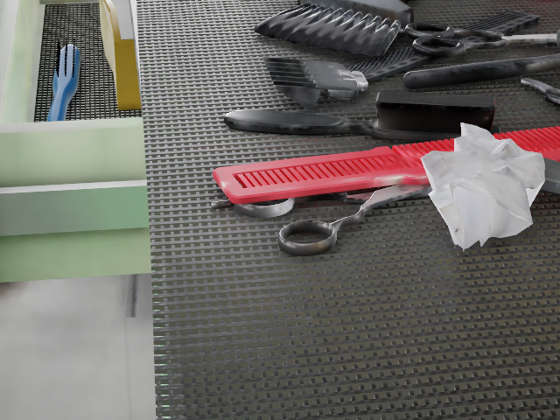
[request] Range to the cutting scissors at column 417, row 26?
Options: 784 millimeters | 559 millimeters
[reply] 784 millimeters
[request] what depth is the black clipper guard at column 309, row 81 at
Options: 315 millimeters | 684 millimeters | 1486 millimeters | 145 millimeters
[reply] 684 millimeters
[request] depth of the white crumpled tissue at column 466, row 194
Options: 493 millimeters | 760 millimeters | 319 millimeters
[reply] 493 millimeters
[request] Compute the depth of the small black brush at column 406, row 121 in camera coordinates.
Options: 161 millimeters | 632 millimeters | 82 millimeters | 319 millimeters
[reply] 632 millimeters
